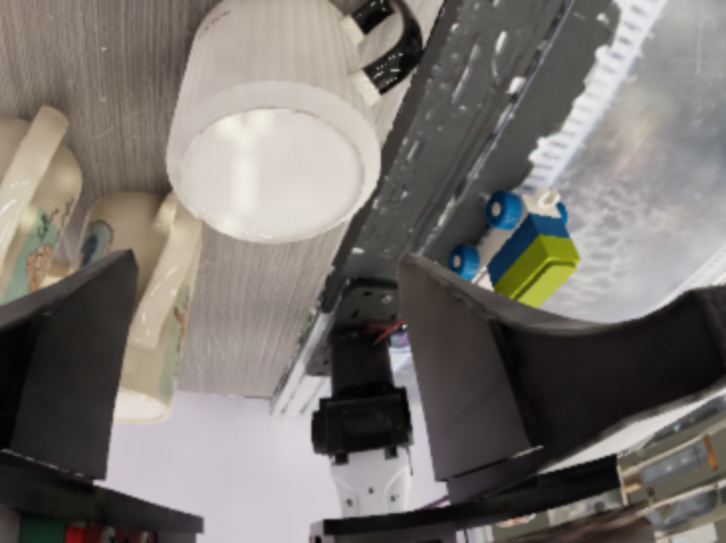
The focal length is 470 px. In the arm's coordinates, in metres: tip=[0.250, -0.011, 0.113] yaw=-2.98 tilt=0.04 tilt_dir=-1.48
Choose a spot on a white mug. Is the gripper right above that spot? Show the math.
White mug: pixel (274, 54)
Where the gripper would land: (267, 155)
Offset right in the picture ~ 0.003 m
Offset up in the picture ~ 0.031 m
Picture right, in the arm's axes = (cos(yaw), sin(yaw)) = (cos(-2.98), sin(-2.98)) = (-0.987, -0.161)
Picture up, in the arm's axes = (-sin(yaw), cos(yaw)) = (0.161, -0.987)
Move = offset right * picture right + offset up * picture up = 0.003 * (-0.987, -0.161) + 0.031 * (0.161, -0.987) = (0.002, -0.031) m
Goal = tip + move = (0.250, -0.011) + (0.002, -0.031) = (0.252, -0.042) m
Distance to move = sqrt(0.002**2 + (-0.031)**2) = 0.031 m
Lined up (within 0.02 m)? 0.031 >= 0.02, so no
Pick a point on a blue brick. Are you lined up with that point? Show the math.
Blue brick: pixel (504, 258)
Where the gripper would land: (267, 155)
Offset right in the picture ~ 0.169 m
Offset up in the picture ~ -0.138 m
Picture right, in the arm's axes = (cos(yaw), sin(yaw)) = (cos(-2.98), sin(-2.98)) = (-0.987, -0.161)
Picture up, in the arm's axes = (-sin(yaw), cos(yaw)) = (0.161, -0.987)
Move = offset right * picture right + offset up * picture up = 0.169 * (-0.987, -0.161) + (-0.138) * (0.161, -0.987) = (-0.189, 0.109) m
Goal = tip + move = (0.250, -0.011) + (-0.189, 0.109) = (0.061, 0.098) m
Distance to move = sqrt((-0.189)**2 + 0.109**2) = 0.218 m
Lined up (within 0.02 m)? 0.218 >= 0.02, so no
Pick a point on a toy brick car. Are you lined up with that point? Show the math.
Toy brick car: pixel (508, 209)
Where the gripper would land: (267, 155)
Offset right in the picture ~ 0.163 m
Offset up in the picture ~ -0.102 m
Picture right, in the arm's axes = (cos(yaw), sin(yaw)) = (cos(-2.98), sin(-2.98)) = (-0.987, -0.161)
Picture up, in the arm's axes = (-sin(yaw), cos(yaw)) = (0.161, -0.987)
Move = offset right * picture right + offset up * picture up = 0.163 * (-0.987, -0.161) + (-0.102) * (0.161, -0.987) = (-0.177, 0.074) m
Goal = tip + move = (0.250, -0.011) + (-0.177, 0.074) = (0.073, 0.063) m
Distance to move = sqrt((-0.177)**2 + 0.074**2) = 0.192 m
Lined up (within 0.02 m)? 0.192 >= 0.02, so no
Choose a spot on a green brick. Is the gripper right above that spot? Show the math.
Green brick: pixel (534, 278)
Where the gripper would land: (267, 155)
Offset right in the picture ~ 0.175 m
Offset up in the picture ~ -0.121 m
Picture right, in the arm's axes = (cos(yaw), sin(yaw)) = (cos(-2.98), sin(-2.98)) = (-0.987, -0.161)
Picture up, in the arm's axes = (-sin(yaw), cos(yaw)) = (0.161, -0.987)
Move = offset right * picture right + offset up * picture up = 0.175 * (-0.987, -0.161) + (-0.121) * (0.161, -0.987) = (-0.192, 0.091) m
Goal = tip + move = (0.250, -0.011) + (-0.192, 0.091) = (0.058, 0.080) m
Distance to move = sqrt((-0.192)**2 + 0.091**2) = 0.212 m
Lined up (within 0.02 m)? 0.212 >= 0.02, so no
